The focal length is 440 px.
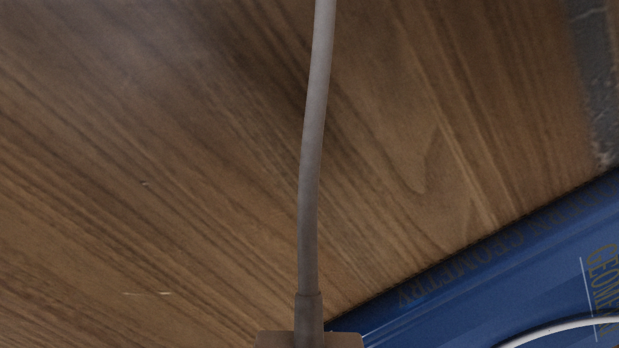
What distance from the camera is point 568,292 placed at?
0.28 m

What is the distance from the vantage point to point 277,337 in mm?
83

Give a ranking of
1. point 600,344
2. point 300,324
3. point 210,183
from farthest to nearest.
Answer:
point 600,344 → point 210,183 → point 300,324

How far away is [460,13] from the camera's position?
185mm

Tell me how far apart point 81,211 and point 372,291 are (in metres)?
0.17

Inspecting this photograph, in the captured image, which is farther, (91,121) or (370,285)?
(370,285)

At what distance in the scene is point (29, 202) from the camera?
19.0 cm

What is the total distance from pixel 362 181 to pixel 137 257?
11.8 cm

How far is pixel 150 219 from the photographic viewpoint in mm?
208

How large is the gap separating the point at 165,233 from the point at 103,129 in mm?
60

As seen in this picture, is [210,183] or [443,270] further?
[443,270]

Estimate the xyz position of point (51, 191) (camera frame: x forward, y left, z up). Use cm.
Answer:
(19.0, 11.0, -0.8)

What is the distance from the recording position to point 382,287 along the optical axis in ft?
0.89

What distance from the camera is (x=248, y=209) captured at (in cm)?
21.7

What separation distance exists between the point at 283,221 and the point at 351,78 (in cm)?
8.0

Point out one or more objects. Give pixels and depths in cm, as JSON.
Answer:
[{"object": "white connector", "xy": [313, 333], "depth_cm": 7.7}]

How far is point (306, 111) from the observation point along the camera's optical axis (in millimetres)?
78

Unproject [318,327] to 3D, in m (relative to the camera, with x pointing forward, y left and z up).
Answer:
(0.078, -0.002, -0.027)
